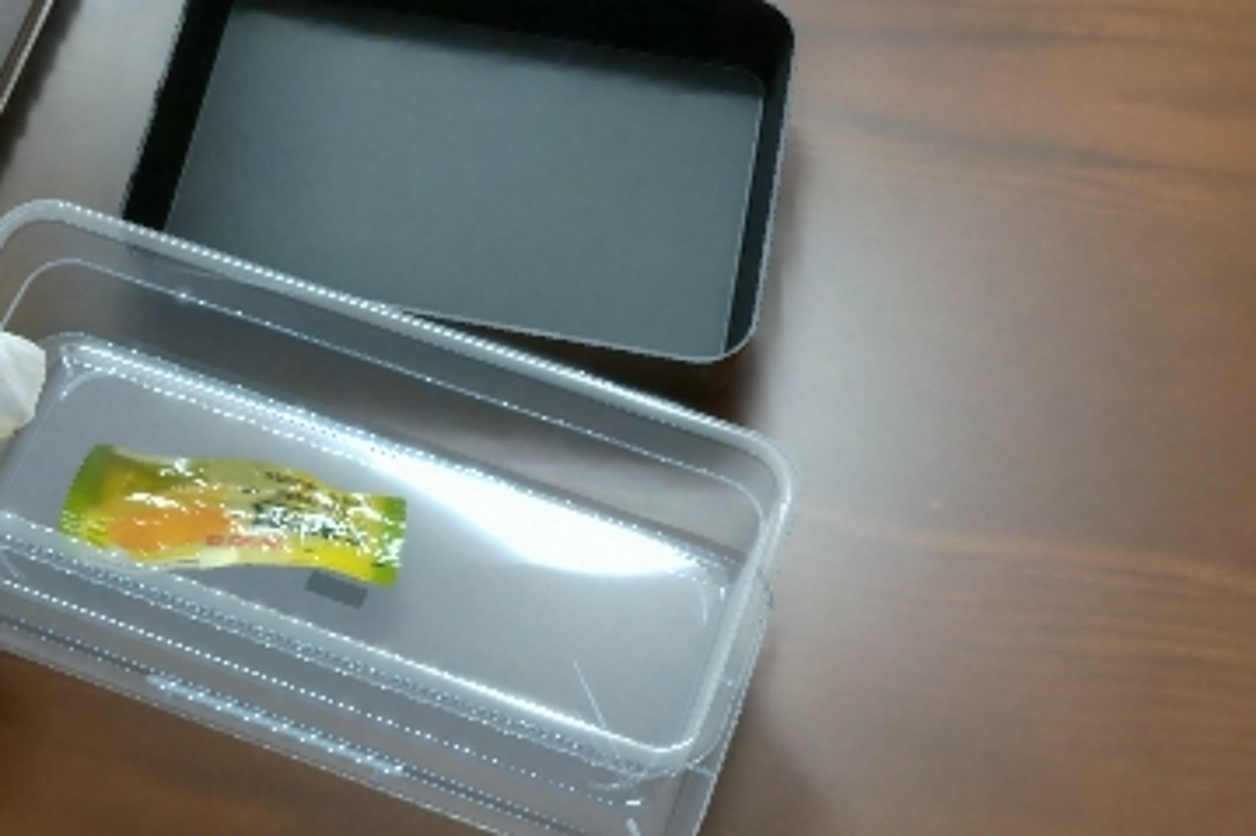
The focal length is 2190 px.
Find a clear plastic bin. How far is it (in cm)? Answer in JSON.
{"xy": [474, 652], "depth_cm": 85.7}
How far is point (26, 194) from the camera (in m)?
0.964
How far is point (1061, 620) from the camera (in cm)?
87.2
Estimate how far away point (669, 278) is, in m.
0.942
